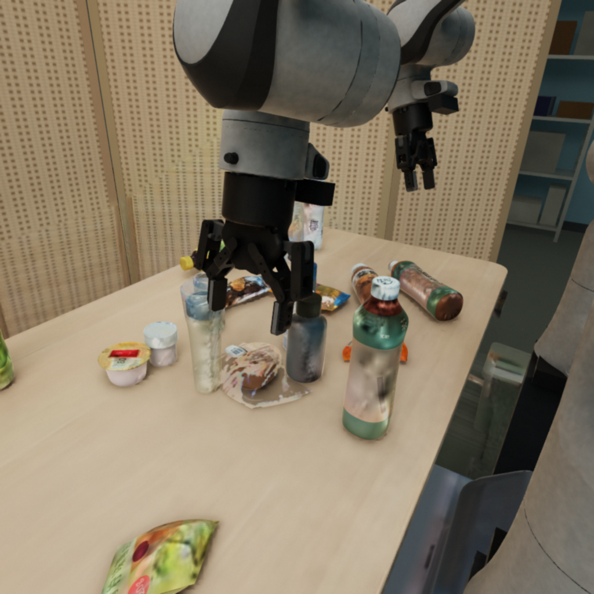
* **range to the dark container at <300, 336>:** 64.6 cm
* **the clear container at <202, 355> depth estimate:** 61.6 cm
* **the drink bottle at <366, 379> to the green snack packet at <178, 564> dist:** 27.5 cm
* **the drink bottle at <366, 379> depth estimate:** 53.9 cm
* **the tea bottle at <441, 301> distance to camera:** 84.7 cm
